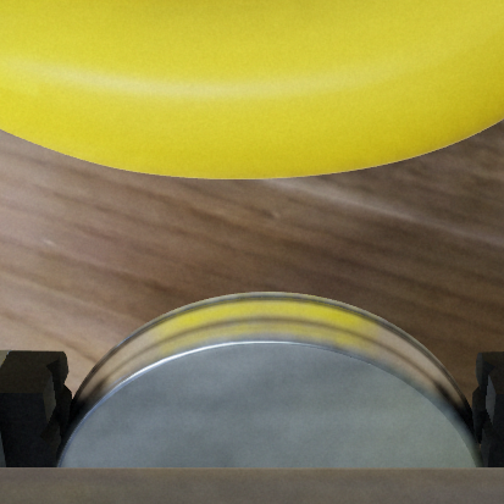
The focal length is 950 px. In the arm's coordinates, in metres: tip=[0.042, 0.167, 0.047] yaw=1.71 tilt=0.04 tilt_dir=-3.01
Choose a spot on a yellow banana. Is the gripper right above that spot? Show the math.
Yellow banana: pixel (420, 11)
Going straight down, the gripper lands at: (277, 242)
Gap right in the picture: about 0.030 m
Gap up in the picture: about 0.063 m
Picture right, in the arm's axes = (cos(yaw), sin(yaw)) = (cos(1.71), sin(1.71)) = (-0.139, 0.990)
Picture up, in the arm's axes = (-sin(yaw), cos(yaw)) = (-0.990, -0.139)
Move = gap right * picture right + gap up * picture up = 0.030 * (-0.139, 0.990) + 0.063 * (-0.990, -0.139) = (-0.067, 0.021) m
New position = tip + move = (0.042, 0.167) + (-0.067, 0.021) = (-0.025, 0.188) m
Distance to move = sqrt((-0.067)^2 + 0.021^2) = 0.070 m
Lined up (within 0.02 m)? 0.070 >= 0.02, so no
